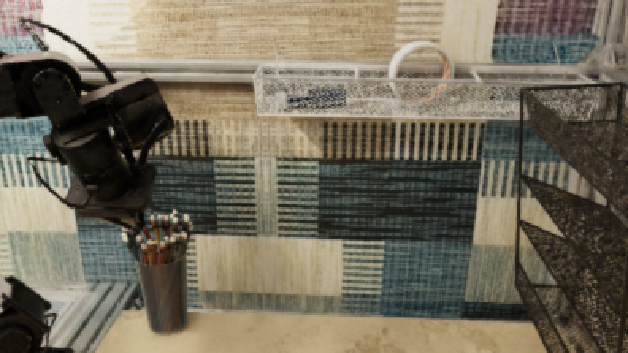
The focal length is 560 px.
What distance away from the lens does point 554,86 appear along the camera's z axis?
2.390 feet

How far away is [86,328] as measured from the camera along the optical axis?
2.854ft

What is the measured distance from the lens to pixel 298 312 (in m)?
0.993

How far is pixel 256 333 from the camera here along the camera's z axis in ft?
2.816

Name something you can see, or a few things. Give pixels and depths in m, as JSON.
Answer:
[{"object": "white tape roll", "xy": [448, 59], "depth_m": 0.772}, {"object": "black mesh shelf organizer", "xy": [595, 214], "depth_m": 0.730}, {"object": "white wire basket", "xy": [257, 78], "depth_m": 0.751}]

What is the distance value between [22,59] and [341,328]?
0.583 m

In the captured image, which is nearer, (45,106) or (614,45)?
(45,106)

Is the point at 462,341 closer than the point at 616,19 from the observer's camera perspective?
No

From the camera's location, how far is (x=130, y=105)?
0.611 meters

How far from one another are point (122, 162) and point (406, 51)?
1.296 feet

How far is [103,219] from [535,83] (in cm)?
57.8

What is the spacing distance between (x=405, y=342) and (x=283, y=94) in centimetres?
40.8

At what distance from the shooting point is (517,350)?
0.826 metres

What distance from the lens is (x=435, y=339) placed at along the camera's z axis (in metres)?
0.848

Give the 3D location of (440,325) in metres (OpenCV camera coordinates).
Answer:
(0.195, 0.232, 0.883)

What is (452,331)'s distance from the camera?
86.7 cm

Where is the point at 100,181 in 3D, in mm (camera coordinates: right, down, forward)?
(-247, 6, 636)

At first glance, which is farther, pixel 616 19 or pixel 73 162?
pixel 616 19
